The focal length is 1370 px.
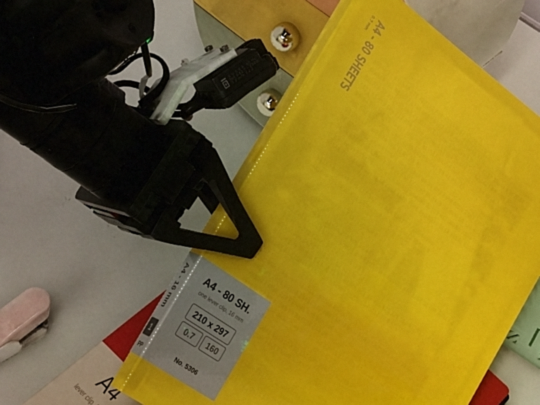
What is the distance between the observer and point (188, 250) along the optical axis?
111.9 centimetres

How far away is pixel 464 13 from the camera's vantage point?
1070 millimetres

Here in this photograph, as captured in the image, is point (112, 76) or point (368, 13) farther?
point (112, 76)

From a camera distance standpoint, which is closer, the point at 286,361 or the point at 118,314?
the point at 286,361

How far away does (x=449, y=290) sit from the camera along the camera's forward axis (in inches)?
37.55

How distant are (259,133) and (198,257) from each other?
14.53 inches

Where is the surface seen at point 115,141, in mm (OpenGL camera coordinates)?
(-91, 36, -808)

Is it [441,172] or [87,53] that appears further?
[441,172]

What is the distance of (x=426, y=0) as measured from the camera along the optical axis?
1031 mm

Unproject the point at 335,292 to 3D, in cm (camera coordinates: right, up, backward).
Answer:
(4.3, -6.0, -91.2)

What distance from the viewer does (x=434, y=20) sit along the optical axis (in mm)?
1041

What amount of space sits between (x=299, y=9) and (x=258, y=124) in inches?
6.55

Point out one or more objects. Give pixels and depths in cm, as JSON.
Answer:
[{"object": "pink stapler", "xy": [15, 321], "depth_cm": 101.3}]

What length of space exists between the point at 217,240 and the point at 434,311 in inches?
7.17

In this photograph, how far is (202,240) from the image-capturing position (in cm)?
84.9

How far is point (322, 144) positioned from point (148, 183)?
0.146 metres

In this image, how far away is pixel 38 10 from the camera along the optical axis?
0.740 metres

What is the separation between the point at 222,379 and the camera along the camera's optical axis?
2.883 ft
